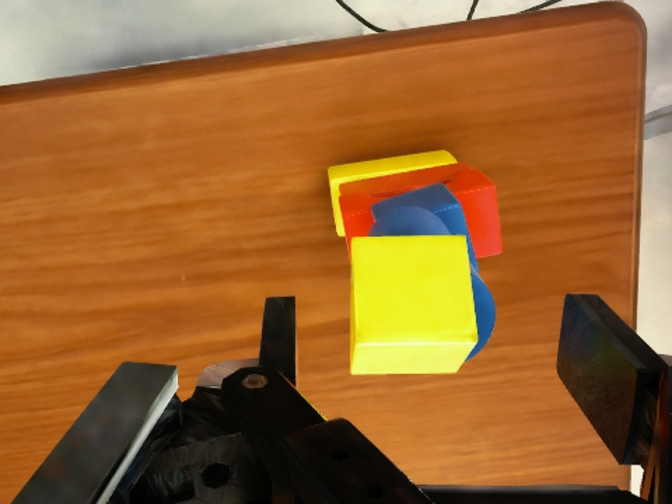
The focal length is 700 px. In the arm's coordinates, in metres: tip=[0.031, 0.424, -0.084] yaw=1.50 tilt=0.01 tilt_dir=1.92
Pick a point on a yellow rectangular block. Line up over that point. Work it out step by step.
Yellow rectangular block: at (352, 174)
Where the gripper would land: (414, 300)
Offset right in the picture: about -0.004 m
Offset up in the picture: about -0.003 m
Picture right, in the arm's axes = (cos(yaw), sin(yaw)) = (cos(1.50), sin(1.50)) = (0.071, 0.997)
Picture up, in the arm's axes = (-sin(yaw), cos(yaw)) = (-0.997, 0.071)
Move = offset right * picture right + offset up * picture up = -0.004 * (0.071, 0.997) + (-0.003) * (-0.997, 0.071) = (0.003, -0.004) m
New position = tip + move = (0.031, 0.424) + (0.003, -0.004) = (0.034, 0.420) m
Length of the move = sqrt(0.003^2 + (-0.004)^2) = 0.005 m
Lined up already (within 0.02 m)? 0.005 < 0.02, so yes
